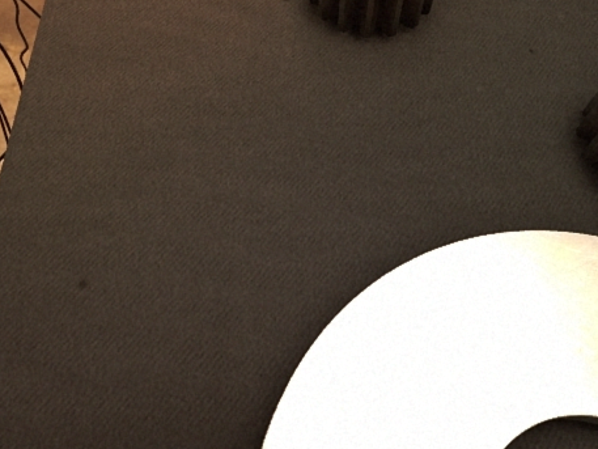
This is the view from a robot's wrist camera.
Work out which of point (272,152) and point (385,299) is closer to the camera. point (385,299)
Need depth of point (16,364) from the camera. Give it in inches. 4 inches
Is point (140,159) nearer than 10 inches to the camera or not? yes
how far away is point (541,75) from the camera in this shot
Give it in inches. 6 inches
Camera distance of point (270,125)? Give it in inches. 6 inches
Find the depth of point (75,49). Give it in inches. 6 inches
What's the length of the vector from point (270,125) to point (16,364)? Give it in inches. 4 inches
